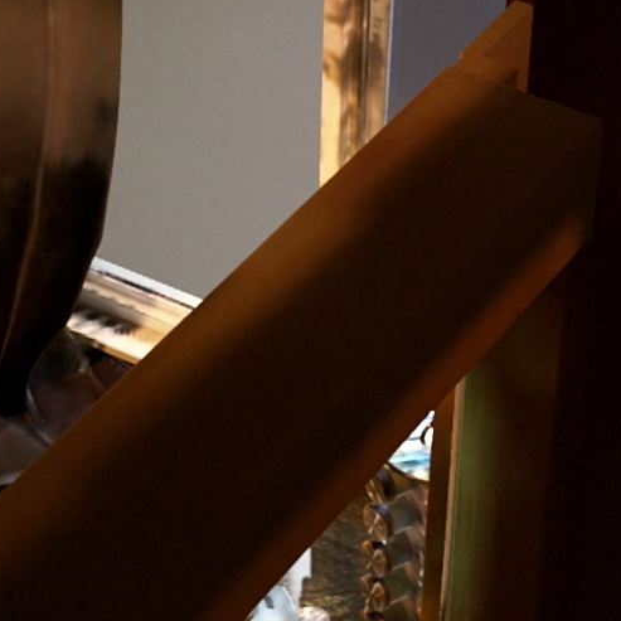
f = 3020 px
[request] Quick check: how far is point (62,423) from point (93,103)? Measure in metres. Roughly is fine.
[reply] The distance is about 0.5 meters.
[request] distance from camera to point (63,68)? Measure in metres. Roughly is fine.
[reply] Roughly 3.7 meters from the viewpoint.
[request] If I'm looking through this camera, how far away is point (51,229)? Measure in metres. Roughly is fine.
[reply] The camera is 3.9 meters from point (51,229).
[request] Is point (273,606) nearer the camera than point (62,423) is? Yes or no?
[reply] yes
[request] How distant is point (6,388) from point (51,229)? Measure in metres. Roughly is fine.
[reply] Estimated: 0.3 meters.
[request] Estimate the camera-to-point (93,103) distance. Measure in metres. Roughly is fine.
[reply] It's 3.8 meters away.
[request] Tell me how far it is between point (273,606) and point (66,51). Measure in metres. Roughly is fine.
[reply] roughly 0.7 meters
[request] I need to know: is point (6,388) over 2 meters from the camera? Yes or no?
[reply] yes
